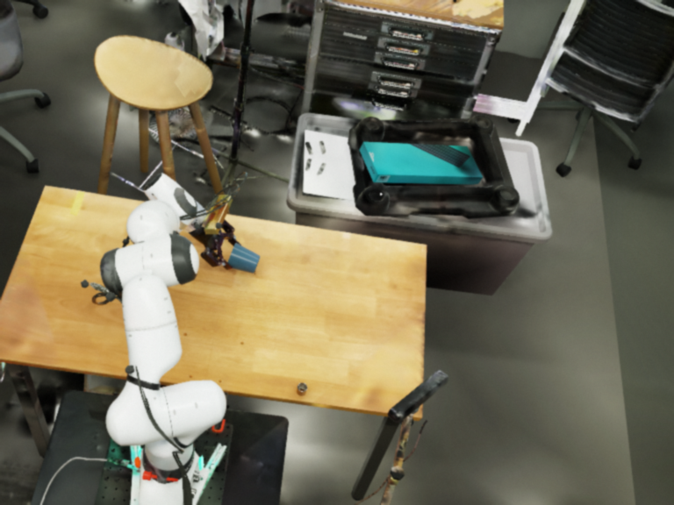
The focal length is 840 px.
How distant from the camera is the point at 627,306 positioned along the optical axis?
3.595 meters

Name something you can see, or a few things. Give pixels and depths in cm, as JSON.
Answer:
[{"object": "stool", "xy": [124, 77], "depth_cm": 282.9}]

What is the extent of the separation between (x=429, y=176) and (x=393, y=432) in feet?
3.341

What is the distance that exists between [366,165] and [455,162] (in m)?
0.376

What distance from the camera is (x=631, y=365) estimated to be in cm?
342.1

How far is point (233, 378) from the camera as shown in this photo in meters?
2.270

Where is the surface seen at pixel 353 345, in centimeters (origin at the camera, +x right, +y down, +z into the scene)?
(4.6, 26.6, 238.2)

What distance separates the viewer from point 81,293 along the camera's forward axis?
7.729ft

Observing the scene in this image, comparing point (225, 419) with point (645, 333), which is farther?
point (645, 333)

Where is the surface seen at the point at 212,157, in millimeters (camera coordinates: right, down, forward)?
(-481, -369, 3236)

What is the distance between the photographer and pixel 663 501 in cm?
308.7

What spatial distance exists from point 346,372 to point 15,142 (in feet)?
6.406

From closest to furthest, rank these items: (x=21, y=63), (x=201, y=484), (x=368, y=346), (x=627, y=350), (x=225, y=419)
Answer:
(x=201, y=484) < (x=225, y=419) < (x=368, y=346) < (x=21, y=63) < (x=627, y=350)

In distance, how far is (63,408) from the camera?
2.185 metres

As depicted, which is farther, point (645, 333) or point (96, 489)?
point (645, 333)

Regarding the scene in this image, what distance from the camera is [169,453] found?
186.7 cm

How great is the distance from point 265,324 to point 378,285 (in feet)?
1.221

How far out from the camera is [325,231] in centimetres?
261.0
